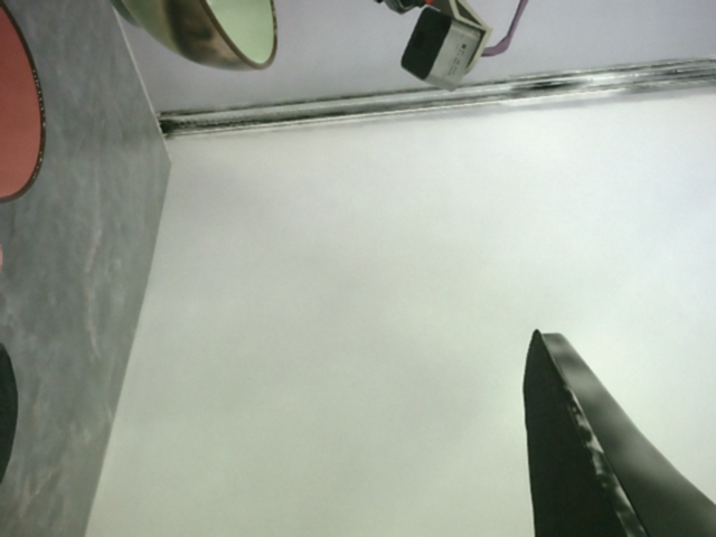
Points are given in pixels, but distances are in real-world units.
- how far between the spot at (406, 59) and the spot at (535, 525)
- ~15.1 inches
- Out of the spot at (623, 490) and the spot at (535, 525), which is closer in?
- The spot at (623, 490)
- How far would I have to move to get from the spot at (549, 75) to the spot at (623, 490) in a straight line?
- ~34.0 inches
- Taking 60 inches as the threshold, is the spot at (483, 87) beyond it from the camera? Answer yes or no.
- No
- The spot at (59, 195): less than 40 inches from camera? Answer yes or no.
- Yes
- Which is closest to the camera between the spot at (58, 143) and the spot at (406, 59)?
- The spot at (406, 59)
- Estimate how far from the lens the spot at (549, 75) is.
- ~34.1 inches
